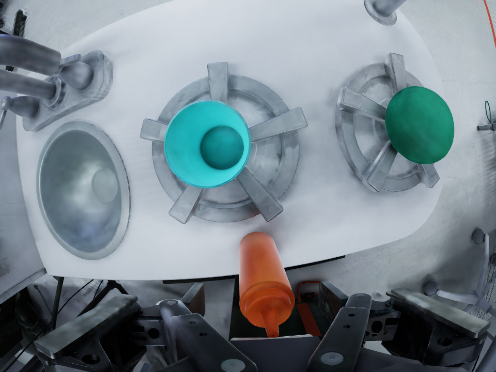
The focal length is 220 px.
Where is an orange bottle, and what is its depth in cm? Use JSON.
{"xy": [254, 265], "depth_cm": 14.8}
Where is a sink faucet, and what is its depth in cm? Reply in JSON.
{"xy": [45, 66], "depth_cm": 9.0}
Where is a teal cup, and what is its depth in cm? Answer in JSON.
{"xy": [199, 131], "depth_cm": 16.4}
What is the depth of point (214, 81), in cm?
16.4
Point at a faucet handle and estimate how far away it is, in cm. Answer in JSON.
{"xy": [71, 75], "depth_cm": 14.7}
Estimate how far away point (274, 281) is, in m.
0.126
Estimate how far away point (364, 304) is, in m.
0.078
